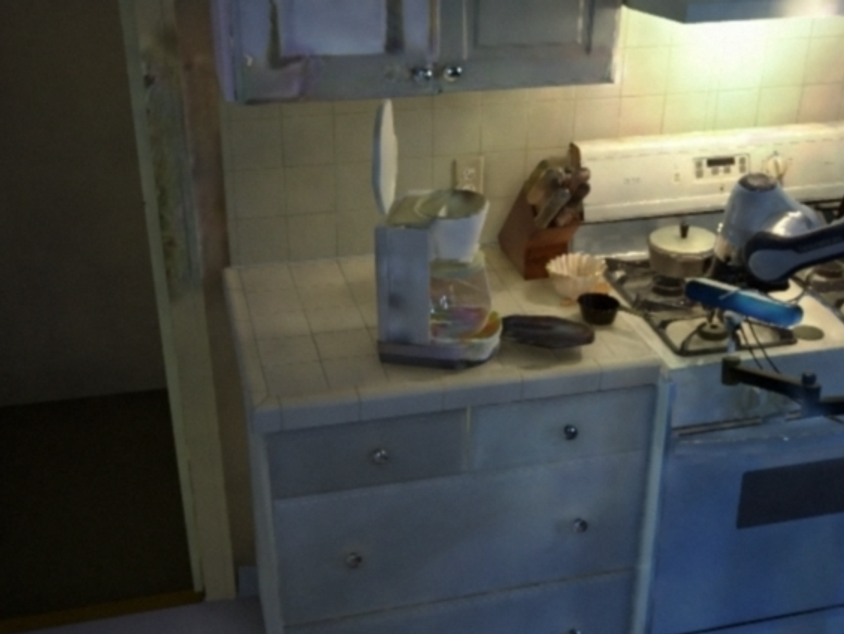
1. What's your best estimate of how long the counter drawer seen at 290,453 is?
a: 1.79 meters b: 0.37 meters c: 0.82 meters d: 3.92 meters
b: 0.37 meters
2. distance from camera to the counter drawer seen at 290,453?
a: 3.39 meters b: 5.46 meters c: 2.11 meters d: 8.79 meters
c: 2.11 meters
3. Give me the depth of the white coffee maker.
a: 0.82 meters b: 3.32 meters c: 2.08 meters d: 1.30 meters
c: 2.08 meters
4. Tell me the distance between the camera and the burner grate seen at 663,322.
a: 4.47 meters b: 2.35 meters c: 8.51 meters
b: 2.35 meters
